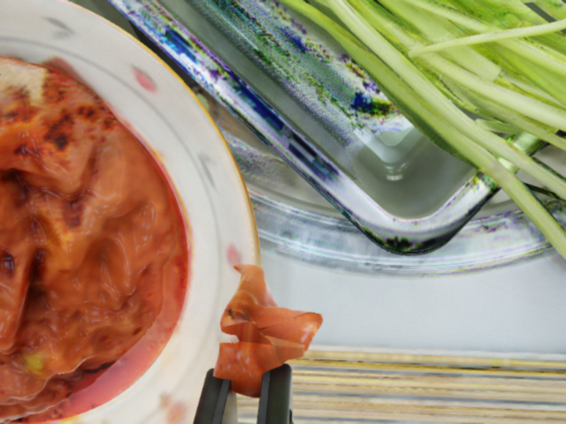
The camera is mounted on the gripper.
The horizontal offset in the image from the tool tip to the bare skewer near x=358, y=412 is 4.4cm right.
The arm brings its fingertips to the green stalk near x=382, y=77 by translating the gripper 4.8cm right, 8.7cm up and 11.8cm forward.
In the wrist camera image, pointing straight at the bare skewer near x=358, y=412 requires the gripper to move down.
